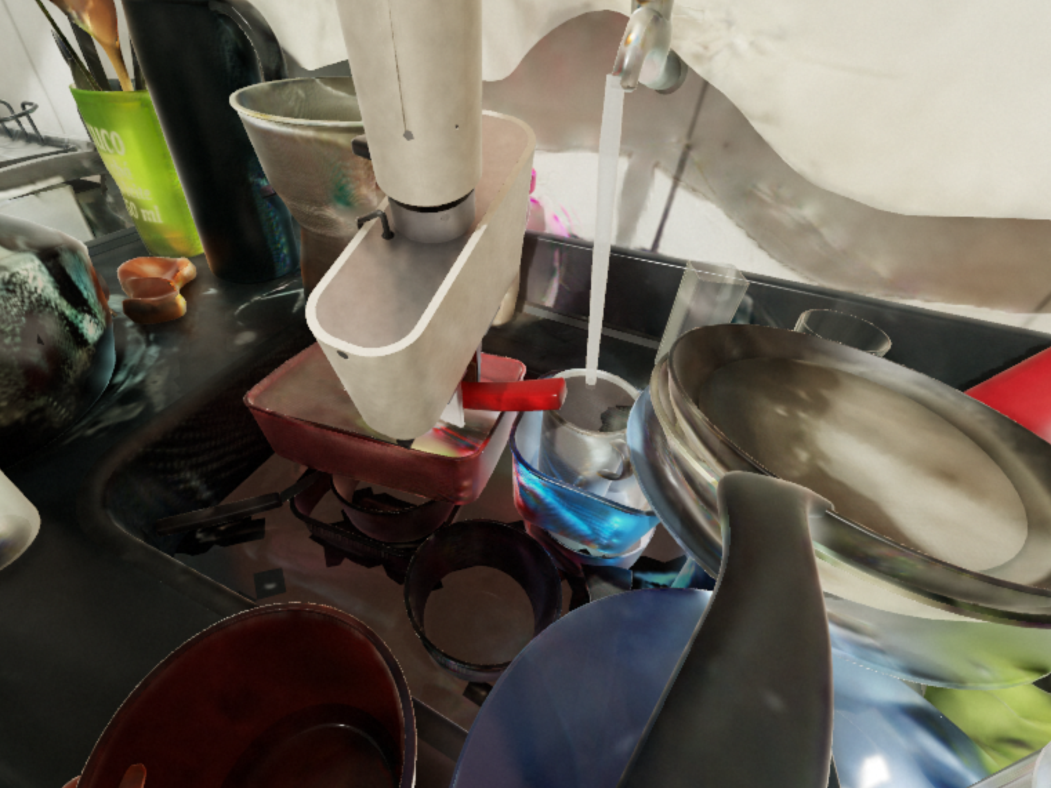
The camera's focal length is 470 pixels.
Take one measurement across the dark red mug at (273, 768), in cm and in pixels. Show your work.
Actual size ≈ 8.9 cm
Opposite edges: (84, 768), (415, 768)
Apparent size = 415 - 84 = 331 px
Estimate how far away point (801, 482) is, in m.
0.237
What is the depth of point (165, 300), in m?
0.468
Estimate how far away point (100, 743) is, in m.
0.130
